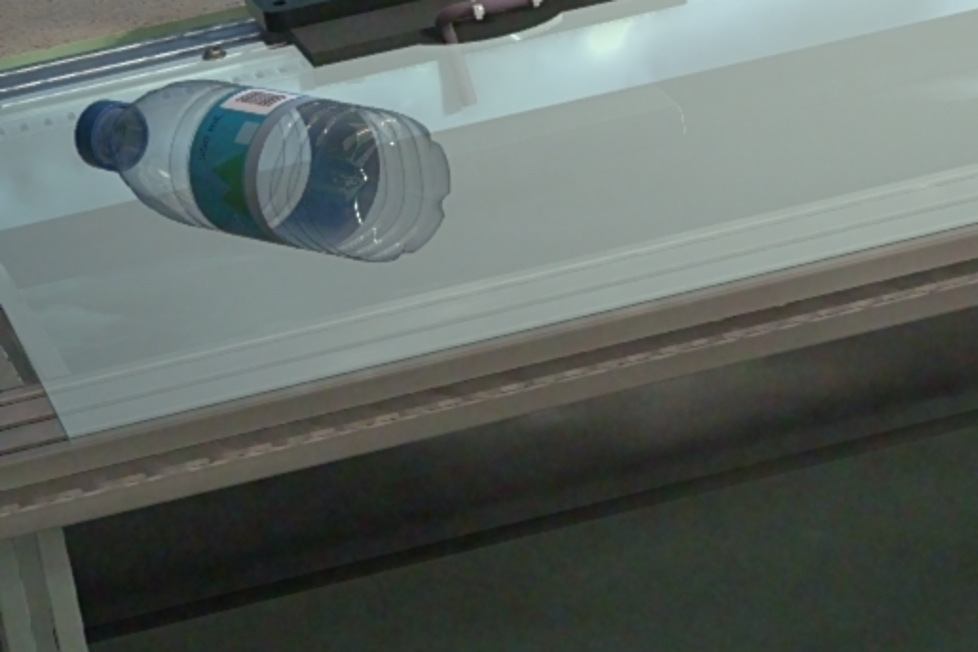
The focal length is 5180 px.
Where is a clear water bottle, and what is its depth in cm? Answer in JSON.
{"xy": [323, 162], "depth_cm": 206.7}
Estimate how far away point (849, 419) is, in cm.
208.0
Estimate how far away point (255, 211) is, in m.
2.104
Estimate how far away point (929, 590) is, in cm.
374.9
